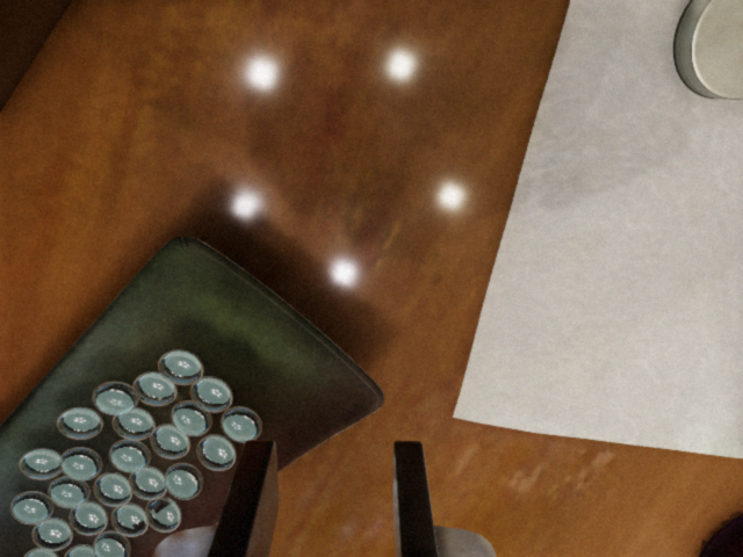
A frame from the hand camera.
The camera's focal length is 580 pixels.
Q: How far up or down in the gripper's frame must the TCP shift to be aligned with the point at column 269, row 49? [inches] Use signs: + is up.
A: 3.9
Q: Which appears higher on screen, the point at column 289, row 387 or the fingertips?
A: the point at column 289, row 387
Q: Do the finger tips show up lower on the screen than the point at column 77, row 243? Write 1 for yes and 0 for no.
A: 1
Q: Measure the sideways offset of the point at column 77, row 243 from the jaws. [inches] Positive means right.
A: -4.3
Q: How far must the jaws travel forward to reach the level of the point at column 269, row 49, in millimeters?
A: 102
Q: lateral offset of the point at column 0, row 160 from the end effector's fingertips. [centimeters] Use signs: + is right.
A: -13.0
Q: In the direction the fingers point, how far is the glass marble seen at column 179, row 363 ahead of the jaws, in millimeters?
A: 81
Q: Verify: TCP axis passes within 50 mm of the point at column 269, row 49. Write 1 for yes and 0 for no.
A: 0
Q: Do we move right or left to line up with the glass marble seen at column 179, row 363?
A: left
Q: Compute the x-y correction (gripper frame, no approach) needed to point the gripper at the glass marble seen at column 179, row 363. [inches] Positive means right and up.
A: [-2.6, -0.7]
